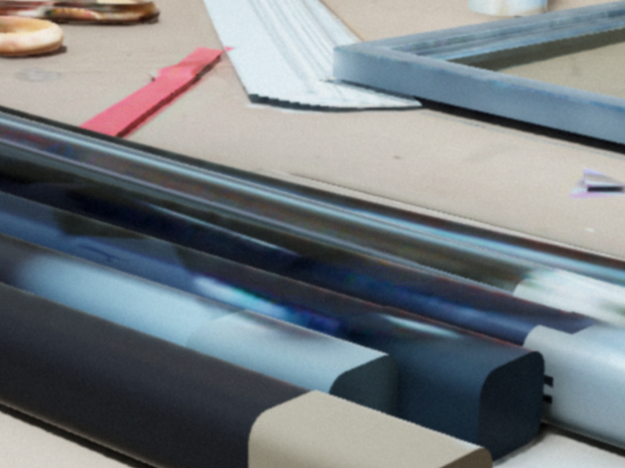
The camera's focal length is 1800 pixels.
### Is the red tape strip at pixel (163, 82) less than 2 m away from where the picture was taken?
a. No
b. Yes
b

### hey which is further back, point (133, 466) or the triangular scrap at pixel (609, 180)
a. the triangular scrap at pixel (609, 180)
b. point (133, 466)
a

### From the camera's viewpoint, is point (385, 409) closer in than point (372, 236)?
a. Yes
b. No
a

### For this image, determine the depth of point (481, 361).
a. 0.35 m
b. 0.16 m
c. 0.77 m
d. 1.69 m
a

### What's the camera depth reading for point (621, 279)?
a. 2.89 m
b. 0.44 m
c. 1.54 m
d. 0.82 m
b

